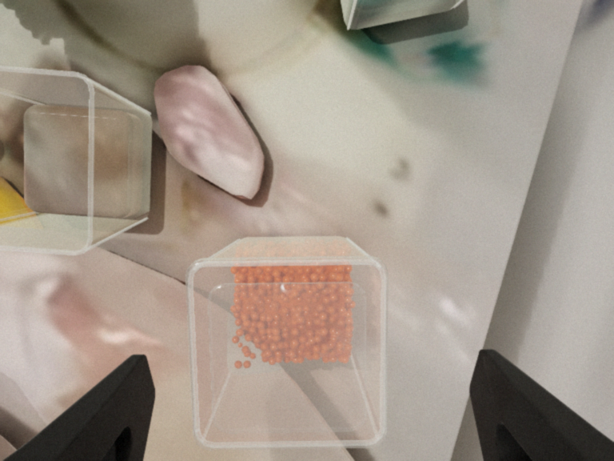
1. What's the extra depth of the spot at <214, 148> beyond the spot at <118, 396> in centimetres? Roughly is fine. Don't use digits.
eight centimetres
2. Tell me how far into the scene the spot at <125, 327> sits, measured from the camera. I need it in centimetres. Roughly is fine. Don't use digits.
sixteen centimetres
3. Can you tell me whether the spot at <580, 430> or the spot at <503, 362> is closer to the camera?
the spot at <580, 430>
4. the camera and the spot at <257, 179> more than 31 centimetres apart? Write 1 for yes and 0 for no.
0
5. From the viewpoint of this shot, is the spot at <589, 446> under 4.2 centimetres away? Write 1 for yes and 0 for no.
0
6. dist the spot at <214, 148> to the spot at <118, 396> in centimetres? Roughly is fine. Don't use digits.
ten centimetres
